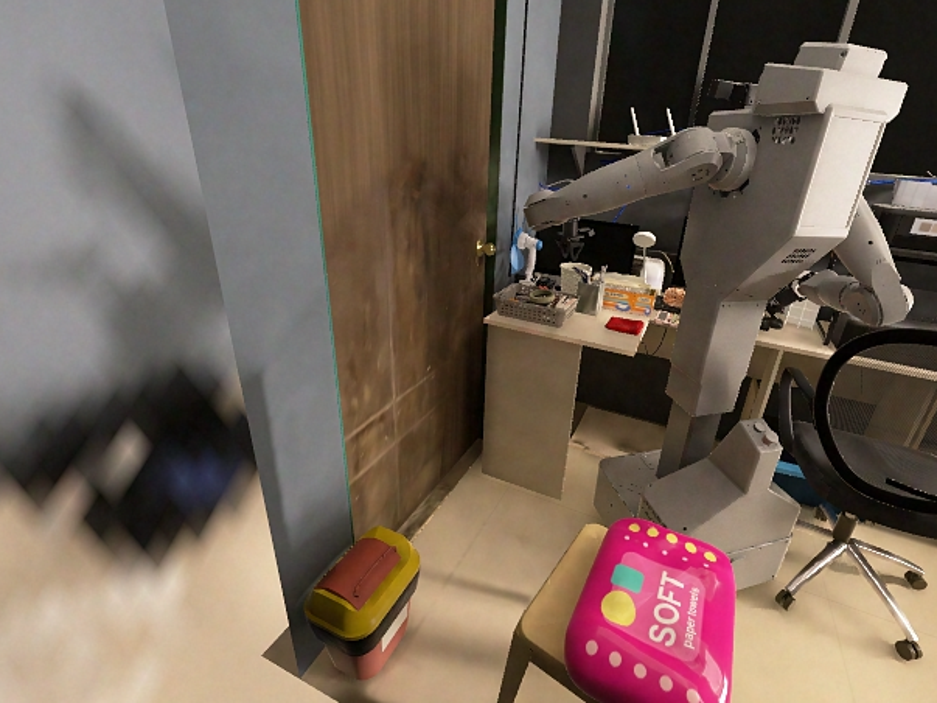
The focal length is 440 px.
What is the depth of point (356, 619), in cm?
103.5
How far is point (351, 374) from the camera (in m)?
1.206
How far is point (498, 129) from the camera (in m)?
1.626
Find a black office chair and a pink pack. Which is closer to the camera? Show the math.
Black office chair: at (919, 403), depth ≈ 113.1 cm
Pink pack: at (654, 612), depth ≈ 86.9 cm
Compare the depths: 86.9 < 113.1
Closer to the camera: pink pack
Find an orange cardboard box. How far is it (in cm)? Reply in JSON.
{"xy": [637, 305], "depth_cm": 180.1}
